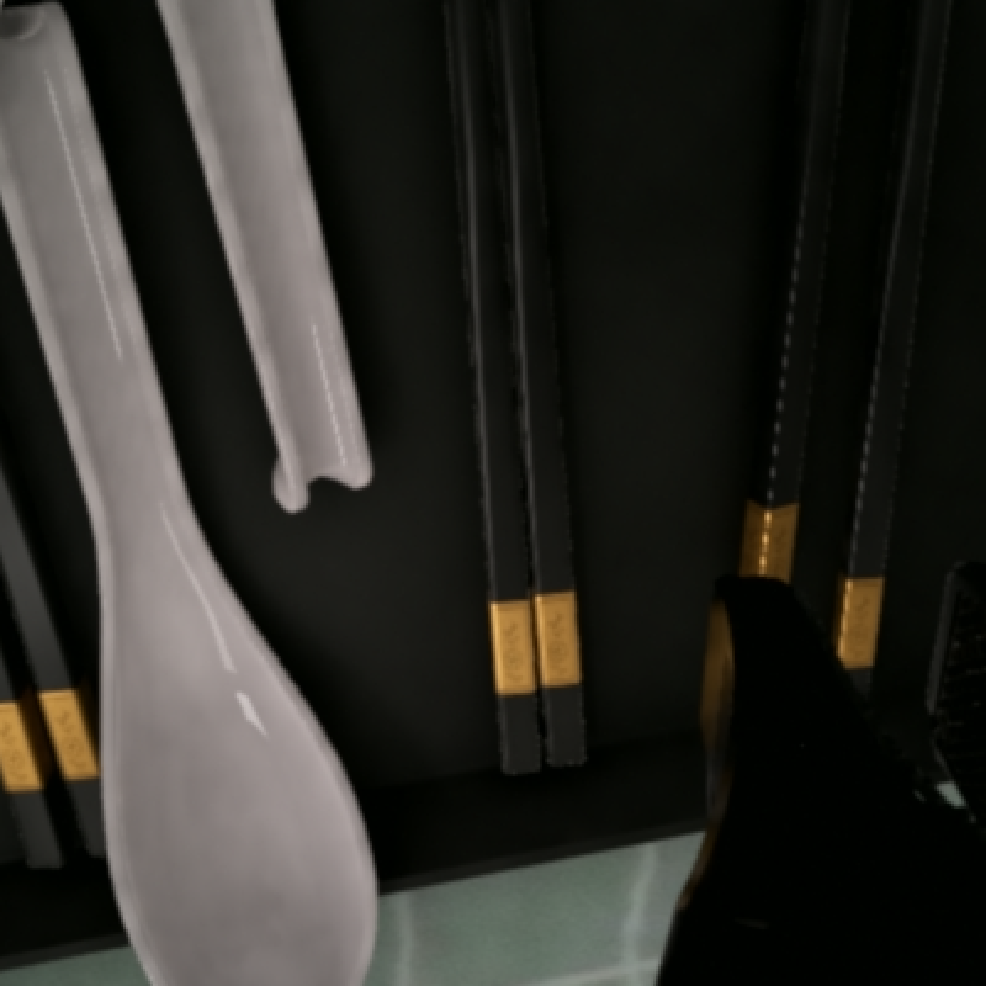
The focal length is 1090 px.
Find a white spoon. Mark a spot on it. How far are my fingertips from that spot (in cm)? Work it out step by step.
Where the fingertips would meet: at (851, 642), depth ≈ 13.0 cm
White spoon: at (269, 230), depth ≈ 14.5 cm
Forward = object depth - fingertip depth = 14.5 - 13.0 = 1.5 cm
Right of the fingertips ≈ -7.3 cm
Down from the fingertips ≈ -5.3 cm
Distance = sqrt(forward^2 + right^2 + down^2) = sqrt(1.5^2 + (-7.3)^2 + (-5.3)^2) = 9.1 cm
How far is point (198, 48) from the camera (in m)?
0.13
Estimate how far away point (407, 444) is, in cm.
17.0
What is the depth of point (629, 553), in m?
0.18
